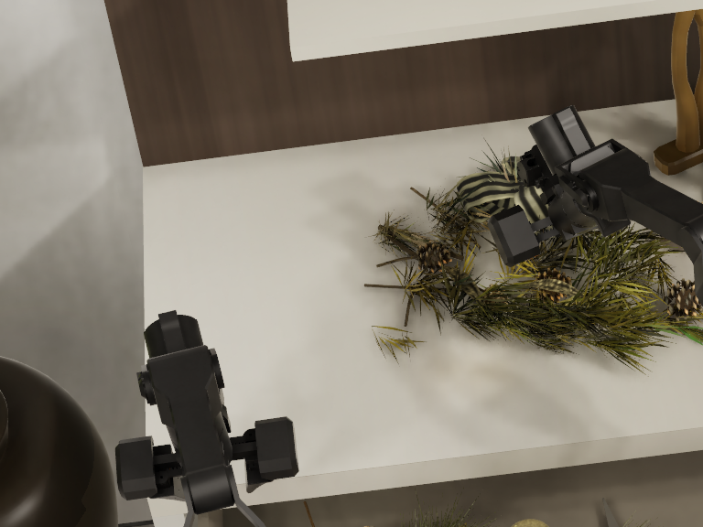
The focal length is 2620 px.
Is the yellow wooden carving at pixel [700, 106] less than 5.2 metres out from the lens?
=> yes
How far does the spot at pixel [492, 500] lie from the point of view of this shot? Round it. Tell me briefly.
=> Somewhere near 3.1 metres.
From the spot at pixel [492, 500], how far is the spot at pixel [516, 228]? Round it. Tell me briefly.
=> About 0.3 metres apart.
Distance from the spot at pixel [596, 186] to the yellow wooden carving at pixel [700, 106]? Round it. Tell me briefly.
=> Somewhere around 0.4 metres.
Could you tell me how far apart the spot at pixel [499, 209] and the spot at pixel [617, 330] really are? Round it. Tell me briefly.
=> Estimated: 0.3 metres.
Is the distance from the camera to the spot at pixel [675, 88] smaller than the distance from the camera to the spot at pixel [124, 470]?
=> no
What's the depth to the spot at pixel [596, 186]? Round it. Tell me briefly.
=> I'd say 2.8 metres.
